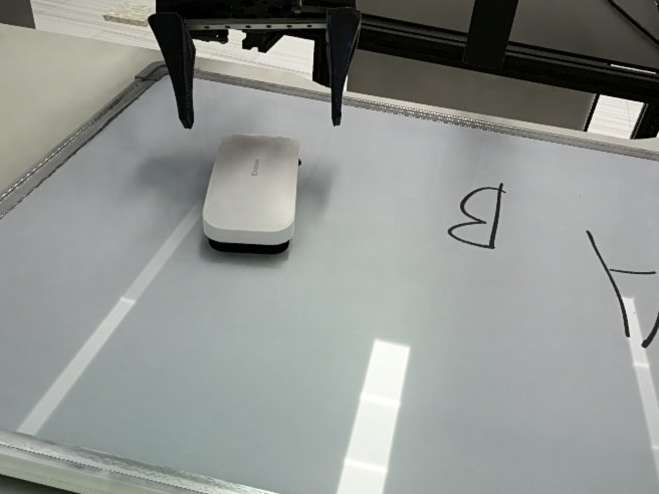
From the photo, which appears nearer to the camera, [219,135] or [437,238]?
[437,238]

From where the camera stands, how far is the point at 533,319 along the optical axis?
1.295 ft

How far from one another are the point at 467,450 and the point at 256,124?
0.358 meters

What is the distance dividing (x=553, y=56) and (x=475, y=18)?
0.452 ft

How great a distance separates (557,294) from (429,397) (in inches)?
5.19

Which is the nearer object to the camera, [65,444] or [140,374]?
[65,444]

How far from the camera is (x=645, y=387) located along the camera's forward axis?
357mm

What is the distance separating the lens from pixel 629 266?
17.53 inches

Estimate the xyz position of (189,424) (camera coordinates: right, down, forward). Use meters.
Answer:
(-0.069, 0.088, 0.318)

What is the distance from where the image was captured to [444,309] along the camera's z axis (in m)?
0.397

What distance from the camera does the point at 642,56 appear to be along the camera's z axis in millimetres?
846

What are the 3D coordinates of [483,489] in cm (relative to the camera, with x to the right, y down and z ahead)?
(7.4, 11.6, 29.9)

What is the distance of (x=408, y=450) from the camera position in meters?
0.314

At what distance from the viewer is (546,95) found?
100.4 centimetres

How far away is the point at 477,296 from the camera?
16.08 inches

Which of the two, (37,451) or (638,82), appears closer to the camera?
(37,451)

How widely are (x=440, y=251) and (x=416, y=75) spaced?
2.149 feet
